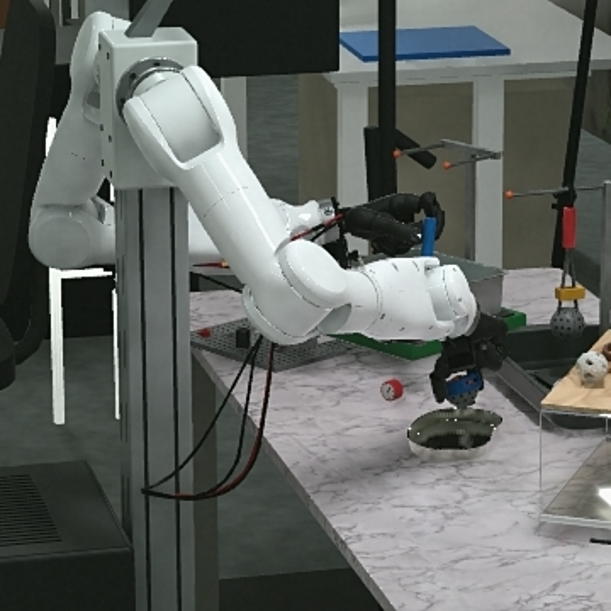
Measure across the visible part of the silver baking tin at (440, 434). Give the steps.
True span ≈ 12.8 cm
Endpoints: (407, 434), (497, 434)
Apparent span = 497 - 407 = 90 px
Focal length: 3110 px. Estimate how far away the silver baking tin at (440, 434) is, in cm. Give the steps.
Depth = focal length * true span / apparent span = 3110 * 12.8 / 90 = 442.3 cm
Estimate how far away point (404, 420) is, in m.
4.517
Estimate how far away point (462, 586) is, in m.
3.864
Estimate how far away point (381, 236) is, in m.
4.655
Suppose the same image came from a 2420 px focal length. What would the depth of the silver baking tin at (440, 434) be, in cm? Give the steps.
Depth = focal length * true span / apparent span = 2420 * 12.8 / 90 = 344.2 cm
